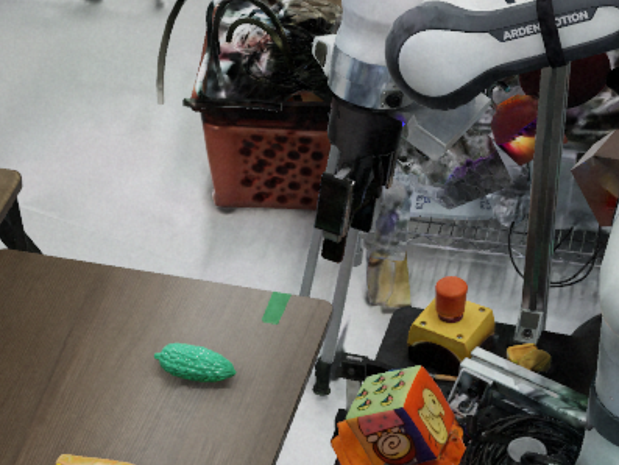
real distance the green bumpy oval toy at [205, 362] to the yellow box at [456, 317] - 0.30m
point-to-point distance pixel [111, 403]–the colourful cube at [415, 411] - 0.42m
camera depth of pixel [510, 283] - 3.77m
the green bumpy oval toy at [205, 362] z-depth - 2.55m
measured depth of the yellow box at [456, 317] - 2.51m
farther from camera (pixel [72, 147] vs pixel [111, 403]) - pixel [72, 147]
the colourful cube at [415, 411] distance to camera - 2.32m
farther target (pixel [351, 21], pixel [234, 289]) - pixel [234, 289]
